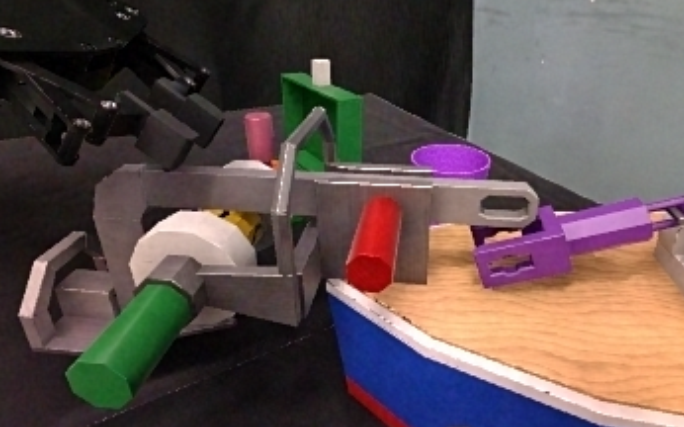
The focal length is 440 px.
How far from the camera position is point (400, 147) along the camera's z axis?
1.958ft

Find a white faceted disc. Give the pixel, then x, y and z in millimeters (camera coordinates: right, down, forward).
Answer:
(218, 240), at (-48, 10, 184)

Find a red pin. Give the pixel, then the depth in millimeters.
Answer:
[370,254], 148 millimeters

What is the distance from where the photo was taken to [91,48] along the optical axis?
0.183 metres

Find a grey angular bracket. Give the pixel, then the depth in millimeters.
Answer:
(89, 319), 260 millimeters

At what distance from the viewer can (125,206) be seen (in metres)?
0.224

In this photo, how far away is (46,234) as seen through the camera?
433 mm

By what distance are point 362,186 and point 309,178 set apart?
1.02 inches

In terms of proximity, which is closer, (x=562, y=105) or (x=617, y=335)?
(x=617, y=335)

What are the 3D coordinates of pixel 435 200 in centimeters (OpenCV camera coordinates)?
(4.2, -0.6, 18.8)

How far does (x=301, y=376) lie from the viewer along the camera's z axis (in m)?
0.270

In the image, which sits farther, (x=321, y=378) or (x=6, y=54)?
(x=321, y=378)

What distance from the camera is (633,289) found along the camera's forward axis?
19.2cm

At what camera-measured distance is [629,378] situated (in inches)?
5.97

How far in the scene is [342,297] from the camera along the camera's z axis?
20.8cm

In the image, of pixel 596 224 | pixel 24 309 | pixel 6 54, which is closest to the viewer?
pixel 6 54

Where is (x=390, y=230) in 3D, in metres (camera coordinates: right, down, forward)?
(0.019, 0.006, 0.164)

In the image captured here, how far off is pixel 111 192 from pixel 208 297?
7.9 centimetres

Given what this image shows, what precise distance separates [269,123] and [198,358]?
15.1 cm

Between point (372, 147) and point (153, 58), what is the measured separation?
1.314ft
